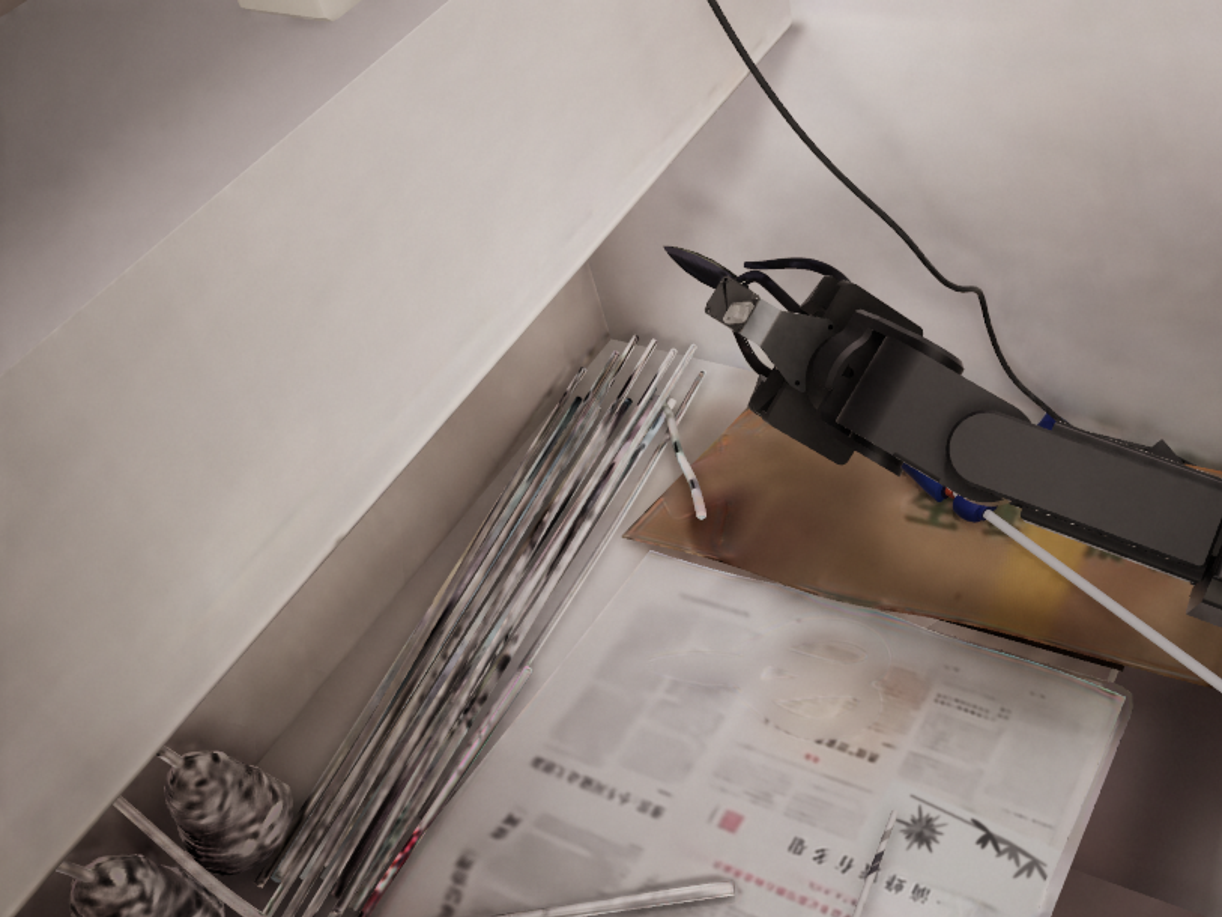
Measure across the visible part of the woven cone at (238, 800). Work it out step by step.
Physical size: about 7.7 cm
Edges: (171, 816), (289, 789)
Apparent size = sqrt((289 - 171)^2 + (816 - 789)^2) = 121 px
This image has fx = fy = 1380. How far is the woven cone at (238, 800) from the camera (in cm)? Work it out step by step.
Depth = focal length * physical size / apparent size = 1380 * 7.7 / 121 = 87.8 cm
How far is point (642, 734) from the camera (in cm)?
94.0
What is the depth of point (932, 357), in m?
0.775
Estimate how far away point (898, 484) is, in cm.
103.8
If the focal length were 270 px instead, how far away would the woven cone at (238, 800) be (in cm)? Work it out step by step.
Depth = focal length * physical size / apparent size = 270 * 7.7 / 121 = 17.2 cm
